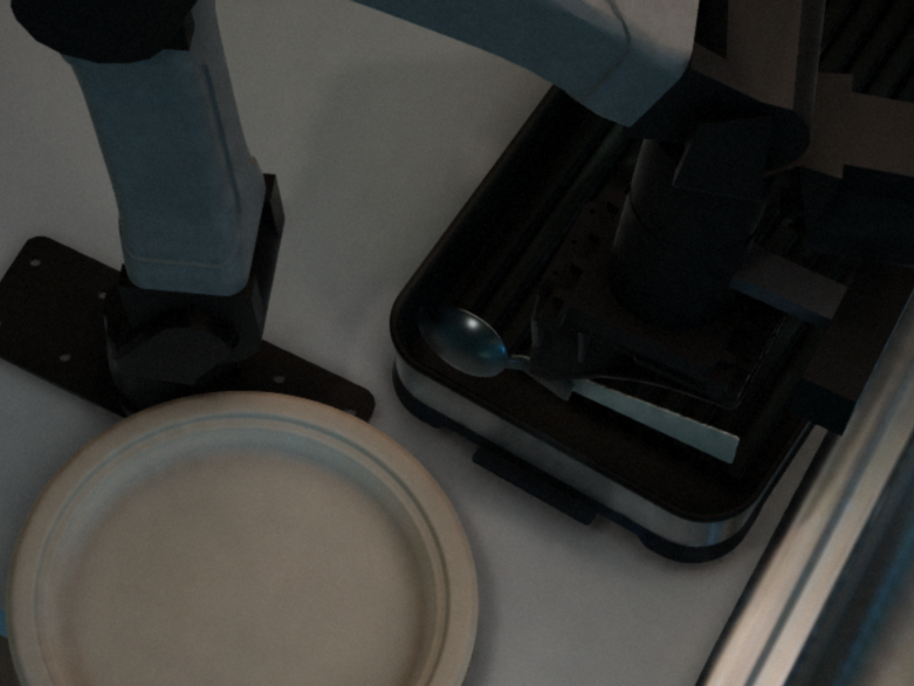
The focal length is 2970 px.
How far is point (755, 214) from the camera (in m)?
1.233
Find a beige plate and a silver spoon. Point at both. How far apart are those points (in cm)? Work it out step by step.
Beige plate: pixel (155, 618), depth ≈ 141.3 cm
Silver spoon: pixel (483, 359), depth ≈ 139.1 cm
Offset across the image ≈ 19.7 cm
Depth offset = 141.3 − 139.1 = 2.2 cm
Total distance = √(offset across the image² + depth offset²) = √(19.7² + 2.2²) = 19.8 cm
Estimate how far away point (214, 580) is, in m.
1.421
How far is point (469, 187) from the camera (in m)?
1.532
